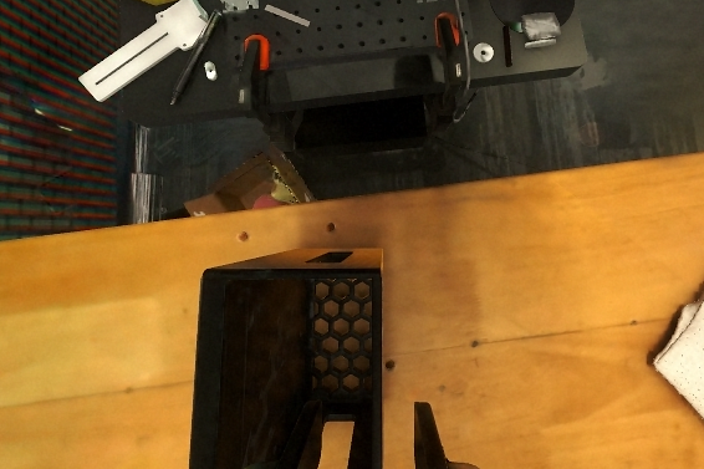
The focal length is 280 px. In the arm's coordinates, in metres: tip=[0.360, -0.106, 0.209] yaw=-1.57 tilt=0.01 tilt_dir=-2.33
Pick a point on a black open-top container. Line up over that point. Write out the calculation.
Black open-top container: at (259, 337)
Spot straight below the gripper: (376, 321)
Error right in the picture ~ -0.062 m
Error up in the picture ~ 0.021 m (measured parallel to the ground, though from here the point appears below the landing spot)
Picture right, in the arm's axes = (cos(yaw), sin(yaw)) = (cos(-1.57), sin(-1.57)) = (0.001, -1.000)
Picture up, in the arm's axes = (-sin(yaw), cos(yaw)) = (1.000, 0.001)
Move = error right * picture right + error up * picture up = -0.062 * (0.001, -1.000) + 0.021 * (1.000, 0.001) = (0.021, 0.062) m
Goal = tip + move = (0.360, -0.106) + (0.021, 0.062) = (0.381, -0.044) m
Length of the move = sqrt(0.021**2 + 0.062**2) = 0.065 m
Lined up before moving (within 0.02 m)? 0.065 >= 0.02, so no
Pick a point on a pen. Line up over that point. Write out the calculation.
Pen: at (179, 91)
Spot straight below the gripper: (376, 321)
Error right in the picture ~ -0.239 m
Error up in the picture ~ 0.245 m
Picture right, in the arm's axes = (cos(yaw), sin(yaw)) = (cos(-1.57), sin(-1.57)) = (0.001, -1.000)
Picture up, in the arm's axes = (-sin(yaw), cos(yaw)) = (1.000, 0.001)
Move = error right * picture right + error up * picture up = -0.239 * (0.001, -1.000) + 0.245 * (1.000, 0.001) = (0.245, 0.239) m
Goal = tip + move = (0.360, -0.106) + (0.245, 0.239) = (0.605, 0.133) m
Length of the move = sqrt(0.245**2 + 0.239**2) = 0.342 m
Lined up before moving (within 0.02 m)? 0.342 >= 0.02, so no
